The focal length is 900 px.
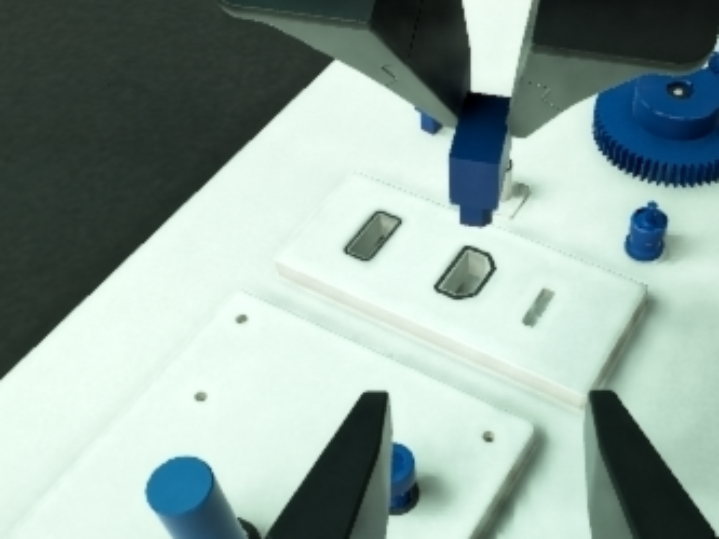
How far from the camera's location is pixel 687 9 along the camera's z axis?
0.141 meters

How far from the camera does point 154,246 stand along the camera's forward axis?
1.091 feet

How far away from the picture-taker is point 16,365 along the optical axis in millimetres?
312

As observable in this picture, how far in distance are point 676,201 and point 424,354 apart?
0.372 ft

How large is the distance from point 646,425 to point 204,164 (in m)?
0.202

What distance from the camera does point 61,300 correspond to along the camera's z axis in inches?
12.95

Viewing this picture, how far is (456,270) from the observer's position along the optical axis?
30.1 cm

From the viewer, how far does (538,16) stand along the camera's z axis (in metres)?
0.145

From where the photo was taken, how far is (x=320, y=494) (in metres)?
0.121

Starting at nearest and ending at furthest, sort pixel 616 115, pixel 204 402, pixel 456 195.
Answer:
pixel 456 195 < pixel 204 402 < pixel 616 115

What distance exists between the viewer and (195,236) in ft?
1.096

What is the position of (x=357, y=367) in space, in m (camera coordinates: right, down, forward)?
(0.000, 0.030, 0.276)

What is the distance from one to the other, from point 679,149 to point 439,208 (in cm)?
9.2

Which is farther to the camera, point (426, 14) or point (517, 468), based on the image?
point (517, 468)

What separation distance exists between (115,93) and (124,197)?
2.55 inches

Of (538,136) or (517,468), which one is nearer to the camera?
(517,468)

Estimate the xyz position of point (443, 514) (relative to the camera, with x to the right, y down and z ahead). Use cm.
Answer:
(2.3, 6.7, 24.0)
